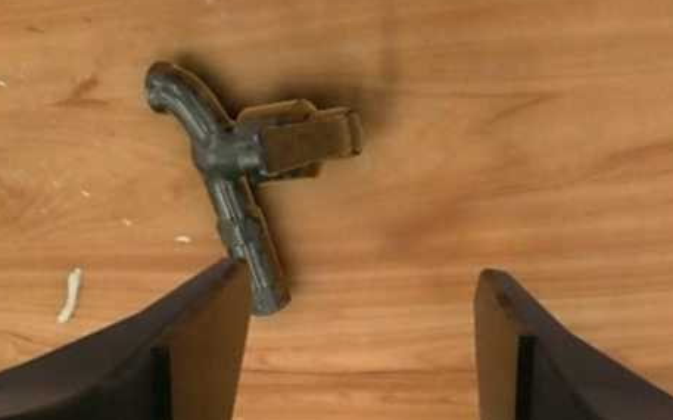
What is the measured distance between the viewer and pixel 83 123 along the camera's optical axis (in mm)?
337

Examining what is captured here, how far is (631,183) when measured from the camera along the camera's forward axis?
28.5cm

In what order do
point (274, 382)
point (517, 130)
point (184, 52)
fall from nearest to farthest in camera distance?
point (517, 130) < point (184, 52) < point (274, 382)

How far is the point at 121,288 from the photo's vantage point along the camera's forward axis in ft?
1.196

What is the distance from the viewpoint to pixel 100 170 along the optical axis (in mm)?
343

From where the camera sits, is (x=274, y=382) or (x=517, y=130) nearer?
(x=517, y=130)

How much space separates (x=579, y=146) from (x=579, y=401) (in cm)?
21.9

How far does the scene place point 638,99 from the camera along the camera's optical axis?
274 mm

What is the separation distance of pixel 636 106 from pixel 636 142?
0.013 m

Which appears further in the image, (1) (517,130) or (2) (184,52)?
(2) (184,52)

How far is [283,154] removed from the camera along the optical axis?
24.2 cm

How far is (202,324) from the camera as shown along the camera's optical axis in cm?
11.3

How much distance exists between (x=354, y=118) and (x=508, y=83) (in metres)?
0.058

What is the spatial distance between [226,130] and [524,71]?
0.372 ft

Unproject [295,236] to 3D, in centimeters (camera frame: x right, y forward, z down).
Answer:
(-1.7, 33.1, 1.2)

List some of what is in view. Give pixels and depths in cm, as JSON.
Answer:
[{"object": "dark grey water faucet", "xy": [292, 149], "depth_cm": 24.6}]

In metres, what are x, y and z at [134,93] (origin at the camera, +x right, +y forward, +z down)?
(-0.081, 0.326, -0.046)

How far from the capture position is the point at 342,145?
271 millimetres
